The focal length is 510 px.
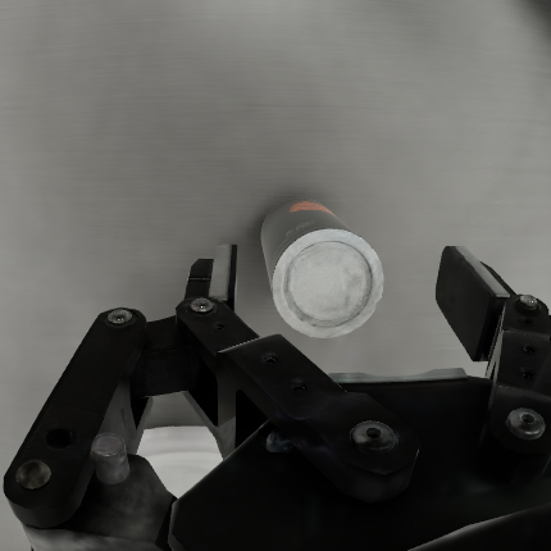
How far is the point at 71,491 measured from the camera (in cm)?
6.7

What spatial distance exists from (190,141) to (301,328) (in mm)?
122

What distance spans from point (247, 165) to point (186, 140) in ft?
0.112

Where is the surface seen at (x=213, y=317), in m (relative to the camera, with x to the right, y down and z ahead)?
(-0.014, 0.009, 0.113)

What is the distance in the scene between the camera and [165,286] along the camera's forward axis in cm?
26.9

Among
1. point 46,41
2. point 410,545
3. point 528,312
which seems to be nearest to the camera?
point 410,545

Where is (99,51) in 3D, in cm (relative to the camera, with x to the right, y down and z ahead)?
(-9.0, -11.4, 23.2)

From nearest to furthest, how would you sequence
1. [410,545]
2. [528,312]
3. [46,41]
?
[410,545] < [528,312] < [46,41]

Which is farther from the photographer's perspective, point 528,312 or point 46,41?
point 46,41

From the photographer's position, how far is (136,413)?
0.365ft

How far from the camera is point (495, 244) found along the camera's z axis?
27.6 cm

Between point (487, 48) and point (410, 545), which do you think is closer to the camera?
point (410, 545)

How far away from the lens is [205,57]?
23.8 centimetres

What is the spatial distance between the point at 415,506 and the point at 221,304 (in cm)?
6.6

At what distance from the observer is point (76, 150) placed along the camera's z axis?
0.246 meters

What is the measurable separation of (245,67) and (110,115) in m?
0.074

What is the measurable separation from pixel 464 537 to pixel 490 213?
0.260m

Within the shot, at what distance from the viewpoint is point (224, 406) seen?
0.331 feet

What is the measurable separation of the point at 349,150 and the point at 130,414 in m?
0.193

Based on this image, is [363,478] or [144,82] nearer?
[363,478]

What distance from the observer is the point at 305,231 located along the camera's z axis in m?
0.177

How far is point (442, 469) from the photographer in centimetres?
7.6

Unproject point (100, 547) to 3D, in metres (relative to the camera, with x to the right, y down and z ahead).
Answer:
(-0.026, 0.044, 0.069)
